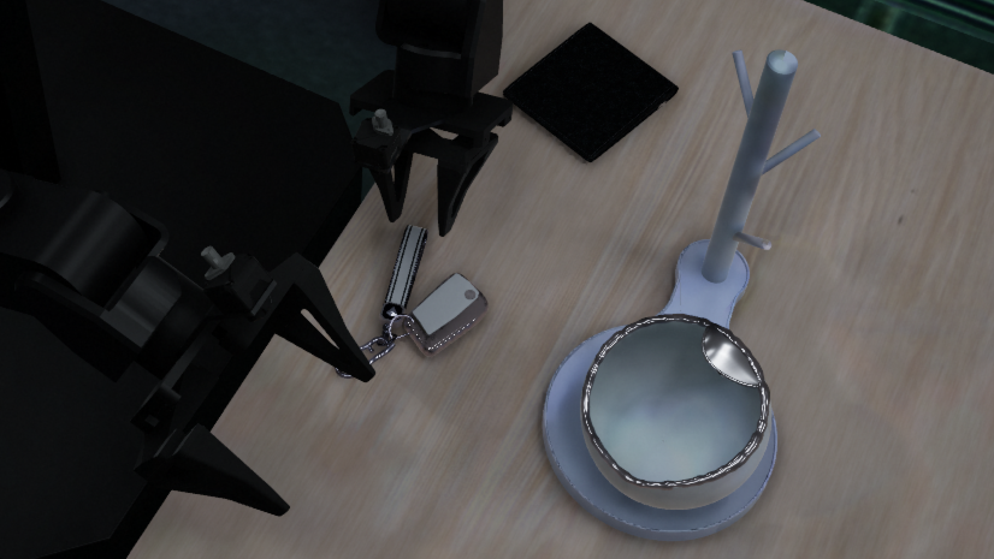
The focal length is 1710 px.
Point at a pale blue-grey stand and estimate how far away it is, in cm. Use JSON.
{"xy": [716, 277], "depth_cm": 130.4}
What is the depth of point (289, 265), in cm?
100.8
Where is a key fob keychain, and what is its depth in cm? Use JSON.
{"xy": [447, 307], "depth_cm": 128.1}
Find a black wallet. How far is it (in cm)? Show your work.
Location: (605, 77)
Edge pixels: (545, 55), (636, 127)
Size in pixels = √((636 − 545)² + (127 − 55)²) = 116 px
Real size ≈ 9.9 cm
Depth = focal length × real size / size in pixels = 1710 × 9.9 / 116 = 145.9 cm
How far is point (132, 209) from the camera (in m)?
0.992
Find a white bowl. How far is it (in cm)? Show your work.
Location: (666, 376)
Edge pixels: (675, 313), (675, 509)
Size in pixels = 509 − 313 = 196 px
Real size ≈ 13.3 cm
Depth = focal length × real size / size in pixels = 1710 × 13.3 / 196 = 116.0 cm
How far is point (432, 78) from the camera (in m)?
1.161
